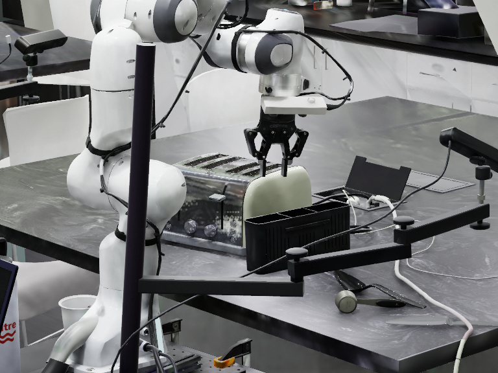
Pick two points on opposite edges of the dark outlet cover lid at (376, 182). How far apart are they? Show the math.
True size ≈ 7.6 cm
Opposite edges: (373, 194), (381, 165)
Size in the image = √((381 − 373)² + (194 − 165)²) = 30 px
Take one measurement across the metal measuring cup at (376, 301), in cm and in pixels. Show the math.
True size ≈ 14.3 cm
Opposite edges: (335, 301), (403, 301)
Size in the image = 403 − 335 = 68 px
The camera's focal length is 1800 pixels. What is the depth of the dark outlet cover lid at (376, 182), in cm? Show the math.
Depth = focal length × true size / size in the image = 1800 × 7.6 / 30 = 456.0 cm
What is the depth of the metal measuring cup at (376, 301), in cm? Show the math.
Depth = focal length × true size / size in the image = 1800 × 14.3 / 68 = 378.5 cm
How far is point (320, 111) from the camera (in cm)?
371.6
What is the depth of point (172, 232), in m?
4.07
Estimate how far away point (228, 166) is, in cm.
406.3
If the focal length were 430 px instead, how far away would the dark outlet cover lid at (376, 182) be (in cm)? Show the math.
Depth = focal length × true size / size in the image = 430 × 7.6 / 30 = 108.9 cm
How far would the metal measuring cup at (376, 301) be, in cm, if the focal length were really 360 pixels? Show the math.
Depth = focal length × true size / size in the image = 360 × 14.3 / 68 = 75.7 cm
